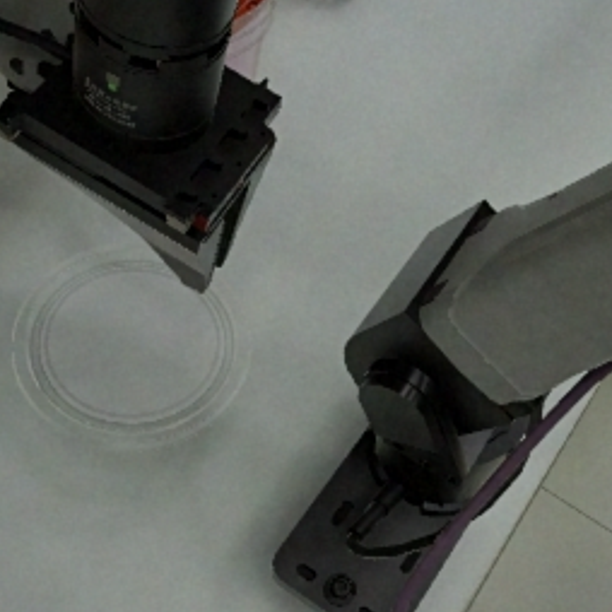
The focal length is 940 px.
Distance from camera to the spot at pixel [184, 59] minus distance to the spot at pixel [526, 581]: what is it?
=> -1.058 m.
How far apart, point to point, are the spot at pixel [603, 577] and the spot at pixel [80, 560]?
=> 1.156 m.
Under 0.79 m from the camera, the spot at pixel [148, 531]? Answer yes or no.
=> Yes.
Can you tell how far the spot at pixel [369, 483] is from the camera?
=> 0.467 m.
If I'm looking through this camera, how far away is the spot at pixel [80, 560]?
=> 0.459 m.
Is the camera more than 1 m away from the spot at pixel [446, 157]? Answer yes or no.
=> No.
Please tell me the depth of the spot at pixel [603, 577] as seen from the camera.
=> 1.420 m.
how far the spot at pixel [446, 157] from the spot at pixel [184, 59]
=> 0.310 m.
